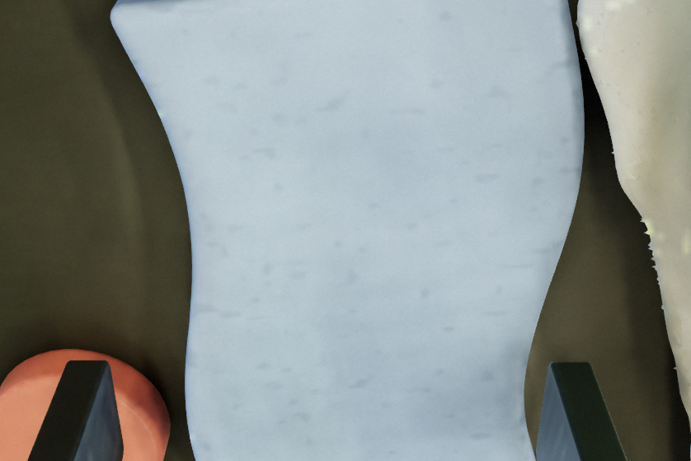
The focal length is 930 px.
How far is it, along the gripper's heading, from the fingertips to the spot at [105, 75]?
Approximately 21 millimetres

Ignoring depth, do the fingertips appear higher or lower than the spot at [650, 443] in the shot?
Higher

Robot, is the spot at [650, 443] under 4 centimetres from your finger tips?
No

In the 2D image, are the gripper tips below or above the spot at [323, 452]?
Above

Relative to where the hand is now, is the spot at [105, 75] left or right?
Left

